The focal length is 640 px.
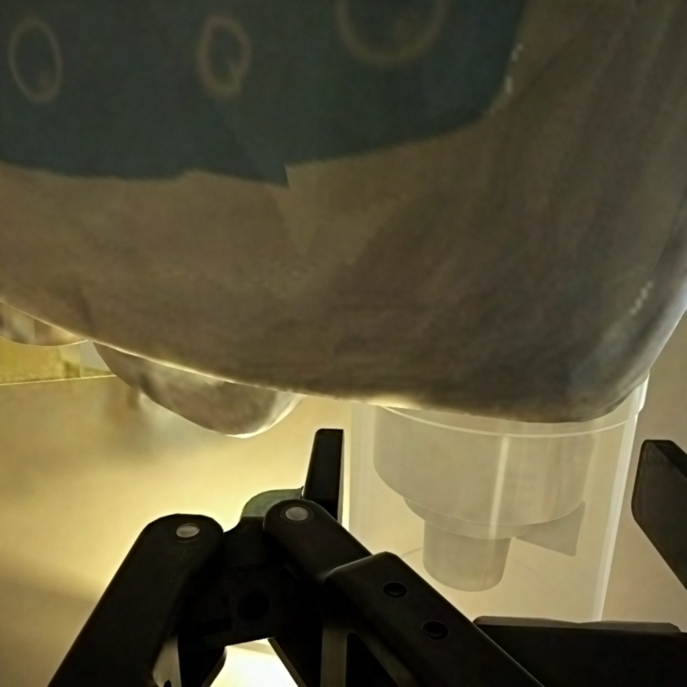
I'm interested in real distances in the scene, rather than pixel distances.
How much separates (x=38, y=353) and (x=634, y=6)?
791mm

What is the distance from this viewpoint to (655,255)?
63 millimetres

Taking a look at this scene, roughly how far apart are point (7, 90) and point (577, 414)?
3.58 inches

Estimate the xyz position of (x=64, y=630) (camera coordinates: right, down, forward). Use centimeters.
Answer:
(-52.2, 53.6, 119.1)

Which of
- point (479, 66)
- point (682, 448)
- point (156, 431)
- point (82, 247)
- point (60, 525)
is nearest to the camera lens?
point (479, 66)

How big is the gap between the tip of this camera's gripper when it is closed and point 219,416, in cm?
7.5

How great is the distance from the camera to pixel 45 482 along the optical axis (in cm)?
104.6

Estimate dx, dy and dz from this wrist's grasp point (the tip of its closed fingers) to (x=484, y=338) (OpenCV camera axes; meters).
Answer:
(-0.022, -0.029, -0.102)

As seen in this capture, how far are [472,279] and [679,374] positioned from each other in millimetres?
880

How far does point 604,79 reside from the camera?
54mm

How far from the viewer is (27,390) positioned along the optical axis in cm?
97.4

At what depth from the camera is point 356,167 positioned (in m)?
0.064

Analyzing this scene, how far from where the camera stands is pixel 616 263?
2.43 inches

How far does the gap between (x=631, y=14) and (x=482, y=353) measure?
3.3 centimetres

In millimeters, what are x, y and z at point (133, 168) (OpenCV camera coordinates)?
(-26, -22, 80)

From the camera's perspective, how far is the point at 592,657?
0.283 ft

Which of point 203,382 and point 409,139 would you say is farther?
point 203,382

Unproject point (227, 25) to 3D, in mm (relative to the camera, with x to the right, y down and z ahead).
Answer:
(-12, -34, 67)

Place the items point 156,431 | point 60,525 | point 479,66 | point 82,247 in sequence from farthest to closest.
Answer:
point 60,525 > point 156,431 > point 82,247 > point 479,66

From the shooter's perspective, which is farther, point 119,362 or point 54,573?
point 54,573

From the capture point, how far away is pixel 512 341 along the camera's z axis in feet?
0.217

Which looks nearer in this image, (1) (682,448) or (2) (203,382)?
(2) (203,382)

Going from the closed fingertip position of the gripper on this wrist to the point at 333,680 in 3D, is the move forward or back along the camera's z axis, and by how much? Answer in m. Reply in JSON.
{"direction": "back", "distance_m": 0.072}

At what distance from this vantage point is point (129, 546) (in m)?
1.082

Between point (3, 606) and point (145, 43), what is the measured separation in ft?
4.500

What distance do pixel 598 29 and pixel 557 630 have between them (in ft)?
0.255

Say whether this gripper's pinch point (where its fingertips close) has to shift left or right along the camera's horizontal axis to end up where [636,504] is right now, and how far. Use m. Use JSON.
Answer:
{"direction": "right", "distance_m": 0.036}
